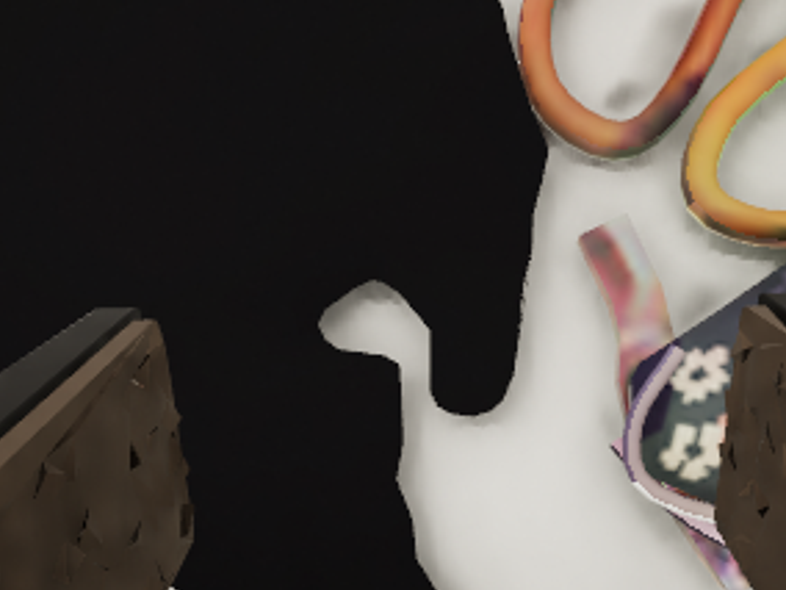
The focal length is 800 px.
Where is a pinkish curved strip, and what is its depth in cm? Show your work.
Location: (637, 297)
Endpoints: (612, 321), (666, 307)
Span in pixels = √((666 - 612)² + (321 - 307)²) = 56 px
Actual span ≈ 1.4 cm
Distance from the camera = focal length × actual span / span in pixels = 800 × 1.4 / 56 = 20.0 cm
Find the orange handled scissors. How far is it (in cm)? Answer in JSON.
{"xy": [759, 231], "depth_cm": 19.7}
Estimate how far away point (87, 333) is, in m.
0.070
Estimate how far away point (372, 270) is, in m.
0.202
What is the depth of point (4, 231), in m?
0.198
